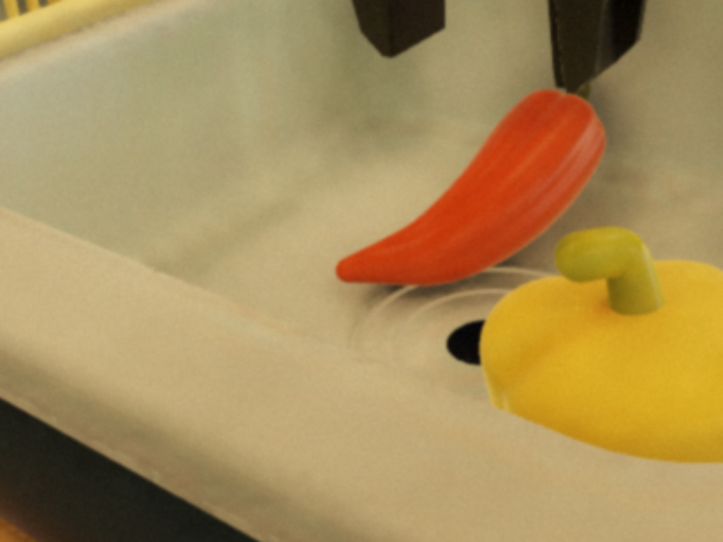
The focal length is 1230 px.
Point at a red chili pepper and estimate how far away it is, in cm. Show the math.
Location: (474, 227)
Edge pixels: (459, 176), (523, 248)
Size in the image = sqrt((523 - 459)^2 + (248 - 176)^2) = 96 px
True size ≈ 2.3 cm
Distance = focal length * true size / size in the image = 1230 * 2.3 / 96 = 29.5 cm
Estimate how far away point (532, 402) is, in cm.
17.9
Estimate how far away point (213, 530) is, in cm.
19.8
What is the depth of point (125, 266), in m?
0.195
